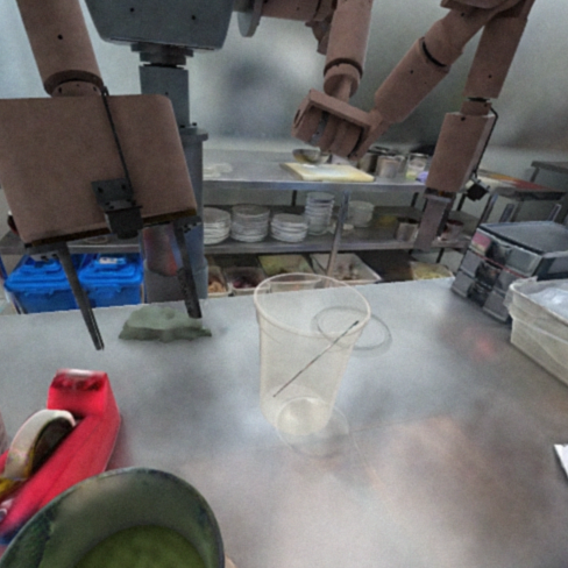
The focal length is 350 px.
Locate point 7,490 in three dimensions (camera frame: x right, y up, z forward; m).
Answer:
(-0.232, -0.173, 0.252)

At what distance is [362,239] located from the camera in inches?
86.06

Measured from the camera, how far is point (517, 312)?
68.6cm

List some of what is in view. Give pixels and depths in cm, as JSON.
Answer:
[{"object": "cutting board", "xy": [348, 170], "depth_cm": 201.1}, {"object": "tall clear plastic tub", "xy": [310, 316], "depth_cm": 49.8}]

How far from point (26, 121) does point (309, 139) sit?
49.0cm

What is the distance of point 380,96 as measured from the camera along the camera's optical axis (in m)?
0.610

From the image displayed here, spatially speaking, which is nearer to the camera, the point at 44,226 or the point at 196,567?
the point at 44,226

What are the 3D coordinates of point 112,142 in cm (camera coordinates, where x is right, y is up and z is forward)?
(-14.2, 11.2, 28.1)

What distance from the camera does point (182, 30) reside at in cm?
66.2

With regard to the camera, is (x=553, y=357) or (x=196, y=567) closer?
(x=196, y=567)

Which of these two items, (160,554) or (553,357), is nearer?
(160,554)

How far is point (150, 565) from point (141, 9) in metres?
0.810

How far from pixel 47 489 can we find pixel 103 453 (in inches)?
4.23

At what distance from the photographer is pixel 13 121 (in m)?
0.246

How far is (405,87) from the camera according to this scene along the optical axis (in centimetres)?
57.5

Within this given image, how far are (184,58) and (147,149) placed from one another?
568 mm

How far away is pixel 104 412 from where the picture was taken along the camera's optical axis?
1.217 ft

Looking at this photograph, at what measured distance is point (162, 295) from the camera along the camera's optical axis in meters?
0.902
